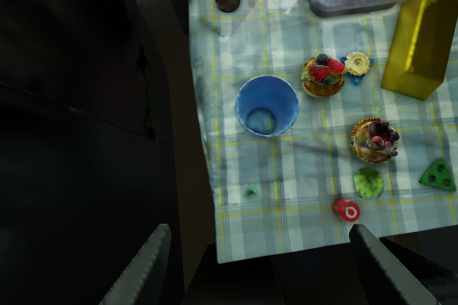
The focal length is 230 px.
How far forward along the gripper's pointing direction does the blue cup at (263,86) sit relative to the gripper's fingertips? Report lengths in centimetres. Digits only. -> 22.7
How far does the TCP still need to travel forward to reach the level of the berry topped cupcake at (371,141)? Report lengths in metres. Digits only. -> 0.181
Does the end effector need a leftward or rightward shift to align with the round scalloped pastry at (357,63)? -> right
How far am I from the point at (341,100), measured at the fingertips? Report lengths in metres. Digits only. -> 0.331
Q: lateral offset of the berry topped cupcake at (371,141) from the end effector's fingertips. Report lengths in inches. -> right 6.6
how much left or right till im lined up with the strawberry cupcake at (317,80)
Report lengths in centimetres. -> right 10.0
